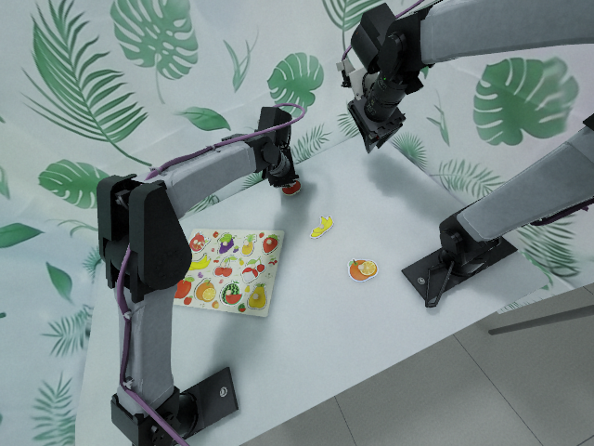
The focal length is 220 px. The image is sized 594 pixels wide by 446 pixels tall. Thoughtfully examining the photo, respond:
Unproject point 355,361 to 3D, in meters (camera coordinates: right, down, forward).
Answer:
(0.110, 0.263, 0.421)

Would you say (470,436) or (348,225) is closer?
(348,225)

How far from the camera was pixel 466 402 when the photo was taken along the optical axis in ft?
2.89

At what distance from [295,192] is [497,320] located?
1094 millimetres

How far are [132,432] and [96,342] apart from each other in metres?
0.39

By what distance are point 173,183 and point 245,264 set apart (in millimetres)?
348

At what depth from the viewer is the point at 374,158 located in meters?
0.67

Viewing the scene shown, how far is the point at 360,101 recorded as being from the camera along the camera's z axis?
449 mm

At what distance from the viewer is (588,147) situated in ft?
0.58

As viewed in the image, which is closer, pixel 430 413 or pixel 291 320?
pixel 291 320

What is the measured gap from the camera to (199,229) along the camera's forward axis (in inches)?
26.57

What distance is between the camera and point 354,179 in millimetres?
649

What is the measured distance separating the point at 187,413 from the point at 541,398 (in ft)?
4.10

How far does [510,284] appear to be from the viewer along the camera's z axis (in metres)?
0.43

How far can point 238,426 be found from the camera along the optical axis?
1.348ft

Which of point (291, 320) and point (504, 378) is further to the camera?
point (504, 378)

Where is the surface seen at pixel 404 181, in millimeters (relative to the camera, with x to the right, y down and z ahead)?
(293, -113, 606)

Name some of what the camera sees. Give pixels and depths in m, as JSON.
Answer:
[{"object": "fruit puzzle board", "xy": [211, 286], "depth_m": 0.572}]
